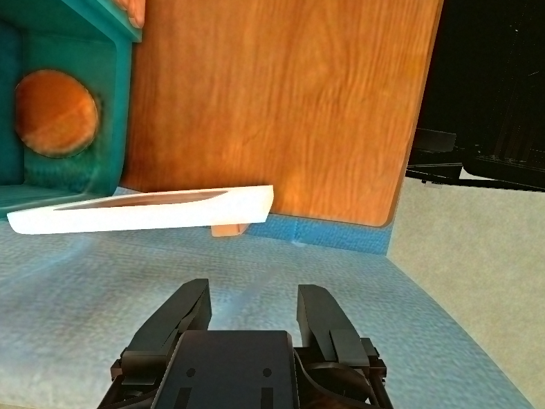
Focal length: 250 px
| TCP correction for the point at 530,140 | Right 0.304 metres; up 0.072 metres |
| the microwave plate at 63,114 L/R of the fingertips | Left |
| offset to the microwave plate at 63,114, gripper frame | Left 0.188 metres; up 0.099 metres; forward 0.141 metres |
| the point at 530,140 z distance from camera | 0.282 metres |
